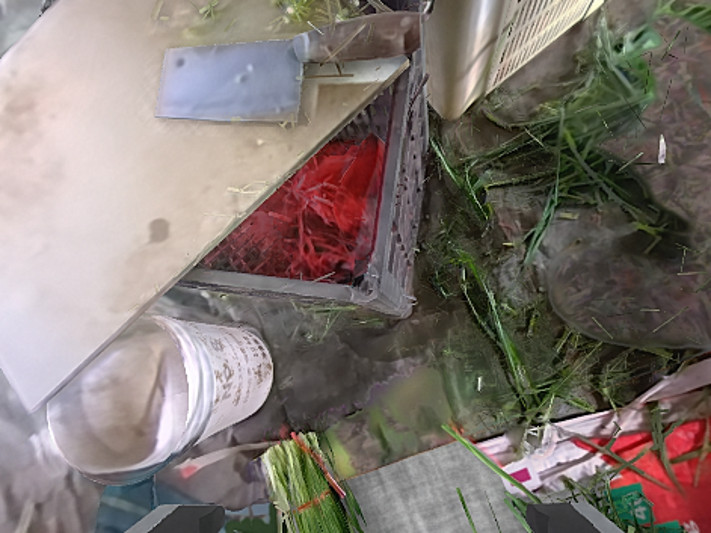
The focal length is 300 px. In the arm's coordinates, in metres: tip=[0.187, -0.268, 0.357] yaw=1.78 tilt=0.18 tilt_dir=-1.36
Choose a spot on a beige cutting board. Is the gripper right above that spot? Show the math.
Beige cutting board: at (92, 258)
Going straight down, the gripper lands at: (430, 360)
Offset right in the picture ~ -0.350 m
Offset up in the picture ~ 0.128 m
Picture right, in the arm's axes = (cos(yaw), sin(yaw)) = (cos(1.78), sin(1.78)) = (-0.208, 0.978)
Picture up, in the arm's axes = (-sin(yaw), cos(yaw)) = (-0.978, -0.208)
Move = offset right * picture right + offset up * picture up = -0.350 * (-0.208, 0.978) + 0.128 * (-0.978, -0.208) = (-0.052, -0.369) m
New position = tip + move = (0.187, -0.268) + (-0.052, -0.369) = (0.135, -0.637) m
Distance to move = sqrt((-0.052)**2 + (-0.369)**2) = 0.373 m
Lined up (within 0.02 m)? 0.373 >= 0.02, so no
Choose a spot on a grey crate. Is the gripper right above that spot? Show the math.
Grey crate: at (408, 130)
Going straight down, the gripper lands at: (430, 360)
Offset right in the picture ~ -0.017 m
Offset up in the picture ~ 0.290 m
Picture right, in the arm's axes = (cos(yaw), sin(yaw)) = (cos(1.78), sin(1.78)) = (-0.208, 0.978)
Picture up, in the arm's axes = (-sin(yaw), cos(yaw)) = (-0.978, -0.208)
Move = offset right * picture right + offset up * picture up = -0.017 * (-0.208, 0.978) + 0.290 * (-0.978, -0.208) = (-0.280, -0.077) m
New position = tip + move = (0.187, -0.268) + (-0.280, -0.077) = (-0.093, -0.345) m
Distance to move = sqrt((-0.280)**2 + (-0.077)**2) = 0.290 m
Lined up (within 0.02 m)? 0.290 >= 0.02, so no
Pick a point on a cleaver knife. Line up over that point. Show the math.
Cleaver knife: at (227, 91)
Going straight down, the gripper lands at: (430, 360)
Offset right in the picture ~ -0.191 m
Offset up in the picture ~ 0.293 m
Picture right, in the arm's axes = (cos(yaw), sin(yaw)) = (cos(1.78), sin(1.78)) = (-0.208, 0.978)
Picture up, in the arm's axes = (-sin(yaw), cos(yaw)) = (-0.978, -0.208)
Move = offset right * picture right + offset up * picture up = -0.191 * (-0.208, 0.978) + 0.293 * (-0.978, -0.208) = (-0.247, -0.248) m
New position = tip + move = (0.187, -0.268) + (-0.247, -0.248) = (-0.060, -0.516) m
Distance to move = sqrt((-0.247)**2 + (-0.248)**2) = 0.350 m
Lined up to begin with (within 0.02 m)? 0.350 >= 0.02, so no
